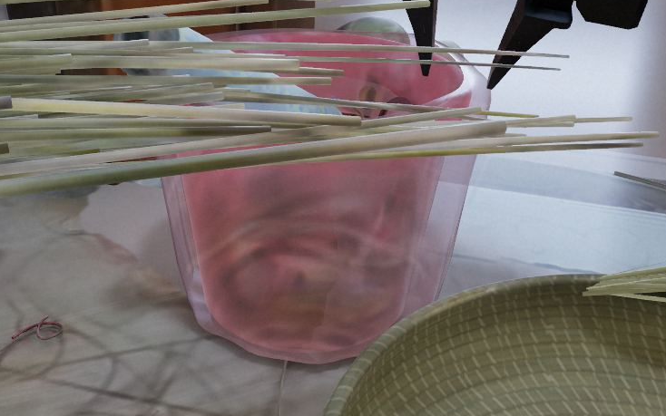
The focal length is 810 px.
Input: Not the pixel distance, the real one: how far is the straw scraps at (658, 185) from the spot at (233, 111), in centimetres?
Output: 72.3 centimetres
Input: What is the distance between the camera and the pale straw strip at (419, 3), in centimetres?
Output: 29.8 centimetres
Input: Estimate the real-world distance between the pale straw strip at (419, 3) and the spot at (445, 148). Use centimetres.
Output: 5.9 centimetres
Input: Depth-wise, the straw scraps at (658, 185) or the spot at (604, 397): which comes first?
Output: The spot at (604, 397)
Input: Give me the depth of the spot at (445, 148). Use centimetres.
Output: 27.8 centimetres
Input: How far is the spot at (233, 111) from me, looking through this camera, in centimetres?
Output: 24.2 centimetres
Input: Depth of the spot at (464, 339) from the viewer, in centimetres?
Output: 47.2 centimetres
